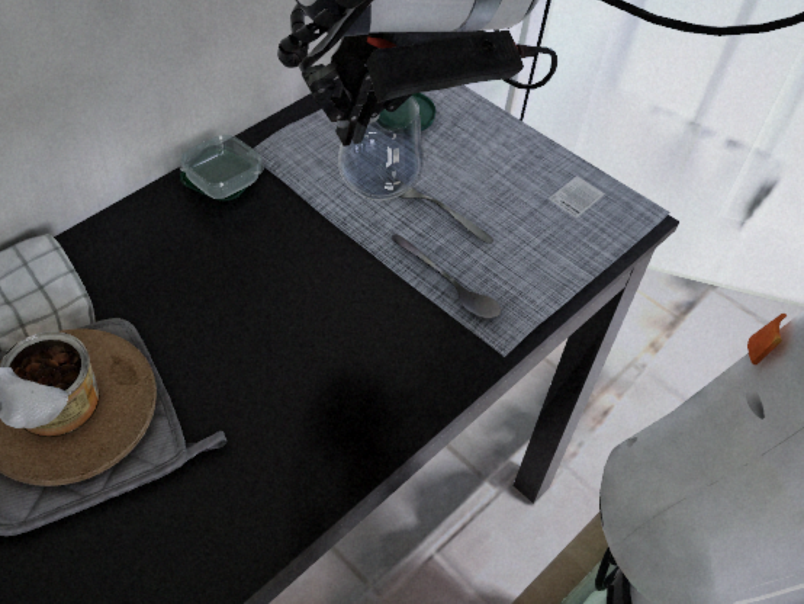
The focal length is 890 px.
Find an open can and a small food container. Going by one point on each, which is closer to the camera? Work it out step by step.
Open can: pixel (58, 418), depth ≈ 86.5 cm
Small food container: pixel (218, 158), depth ≈ 118.1 cm
Comparison: 86.5 < 118.1
Answer: open can
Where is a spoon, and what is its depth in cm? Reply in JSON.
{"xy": [473, 302], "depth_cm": 103.4}
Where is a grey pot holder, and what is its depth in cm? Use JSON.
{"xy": [141, 465], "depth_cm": 88.1}
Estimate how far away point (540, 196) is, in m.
1.154
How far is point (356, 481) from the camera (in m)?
0.886
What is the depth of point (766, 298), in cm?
200.4
